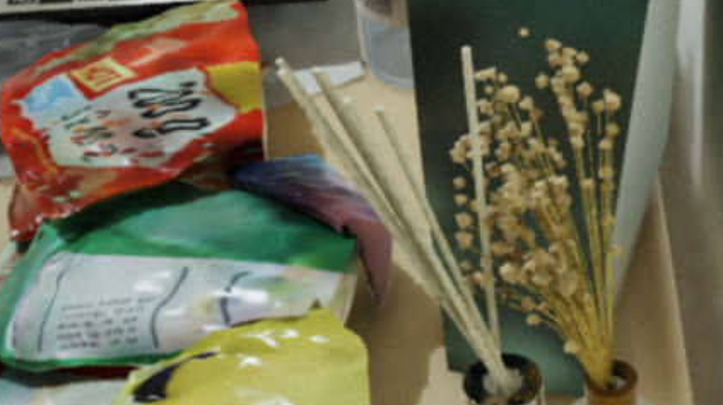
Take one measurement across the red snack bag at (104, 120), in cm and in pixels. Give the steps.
Real size ≈ 13.6 cm
Opposite edges: (3, 145), (261, 84)
Apparent size = √((261 - 3)² + (145 - 84)²) = 265 px
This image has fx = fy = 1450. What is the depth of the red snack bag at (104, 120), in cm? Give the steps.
Distance = focal length × real size / apparent size = 1450 × 13.6 / 265 = 74.4 cm
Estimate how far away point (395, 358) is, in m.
0.70
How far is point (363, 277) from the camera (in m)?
0.75
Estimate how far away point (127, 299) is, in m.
0.66
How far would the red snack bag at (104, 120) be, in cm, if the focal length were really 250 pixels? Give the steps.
Distance = focal length × real size / apparent size = 250 × 13.6 / 265 = 12.8 cm
